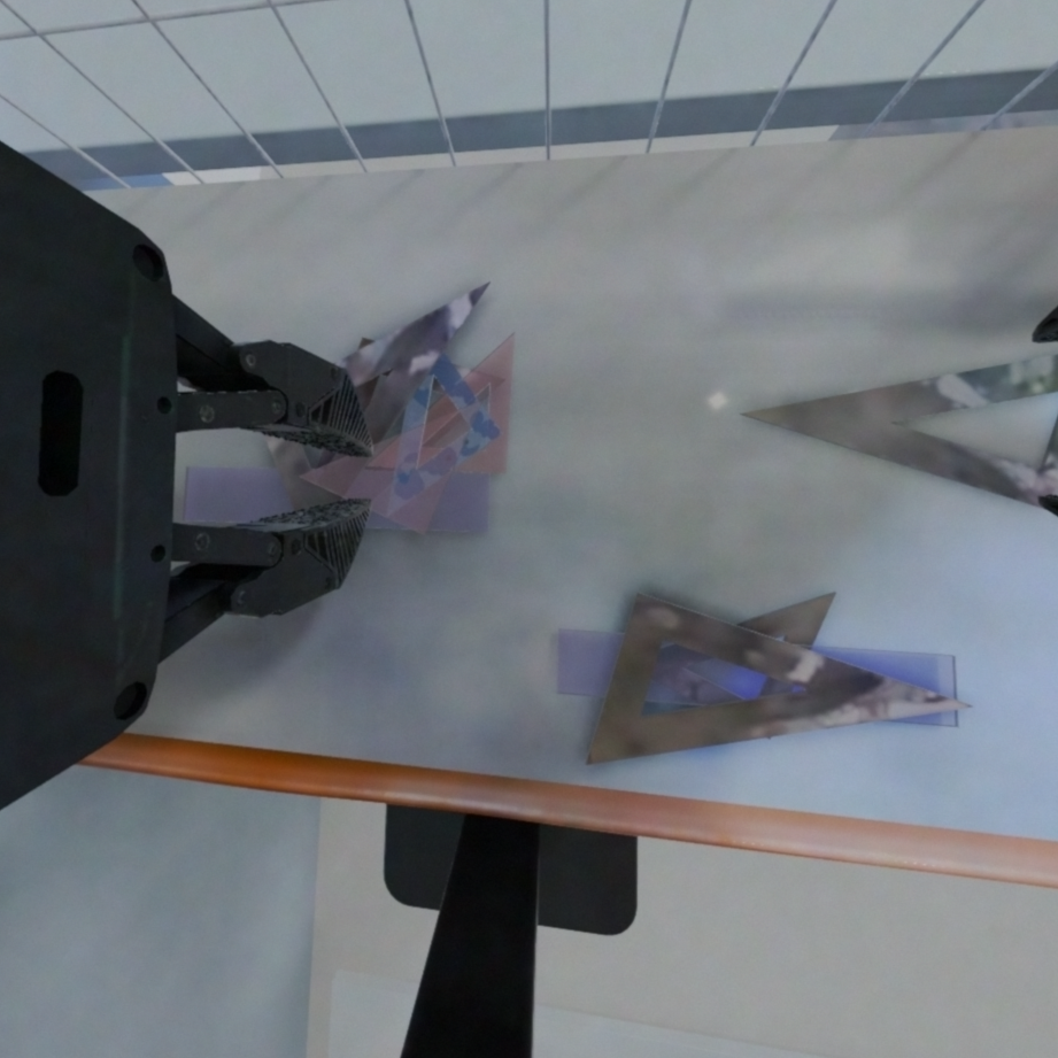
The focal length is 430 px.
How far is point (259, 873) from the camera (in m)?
1.055
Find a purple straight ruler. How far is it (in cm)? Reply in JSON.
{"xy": [255, 493], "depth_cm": 21.7}
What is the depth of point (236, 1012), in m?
0.986
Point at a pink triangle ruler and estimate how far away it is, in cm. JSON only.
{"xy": [442, 438], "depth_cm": 20.1}
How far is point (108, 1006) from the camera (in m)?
0.695
